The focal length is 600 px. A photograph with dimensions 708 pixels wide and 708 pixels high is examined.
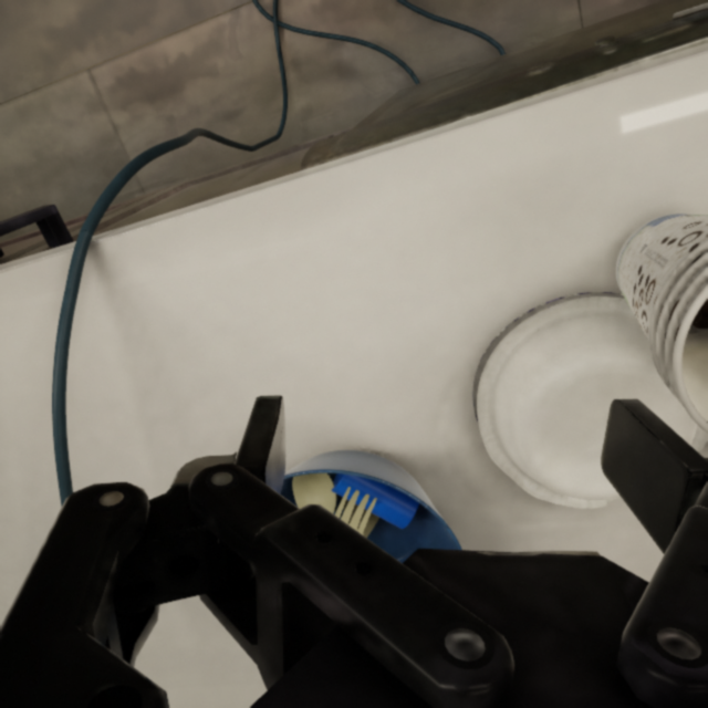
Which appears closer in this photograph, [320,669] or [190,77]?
[320,669]

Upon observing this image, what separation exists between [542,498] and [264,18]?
1.05 metres

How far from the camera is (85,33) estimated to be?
1.18m

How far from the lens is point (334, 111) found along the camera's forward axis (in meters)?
1.17

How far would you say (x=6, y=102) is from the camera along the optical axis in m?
1.27

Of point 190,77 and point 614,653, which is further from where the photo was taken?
point 190,77

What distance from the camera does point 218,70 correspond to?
1170 mm

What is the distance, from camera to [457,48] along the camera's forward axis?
1.09 meters

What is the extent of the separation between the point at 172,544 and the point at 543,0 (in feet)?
3.87

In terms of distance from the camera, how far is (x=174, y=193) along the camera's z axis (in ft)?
3.47

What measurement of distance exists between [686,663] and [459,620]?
0.03 metres

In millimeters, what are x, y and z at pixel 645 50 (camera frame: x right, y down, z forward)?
(174, -181, 360)

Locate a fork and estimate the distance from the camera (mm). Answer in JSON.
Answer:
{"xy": [362, 506], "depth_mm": 438}

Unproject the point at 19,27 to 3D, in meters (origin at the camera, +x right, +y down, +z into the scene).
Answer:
(-0.663, -0.647, 1.196)

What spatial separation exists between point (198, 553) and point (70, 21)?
1370 millimetres

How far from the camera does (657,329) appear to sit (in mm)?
248

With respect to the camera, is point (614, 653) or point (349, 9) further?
point (349, 9)

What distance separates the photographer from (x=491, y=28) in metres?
1.06
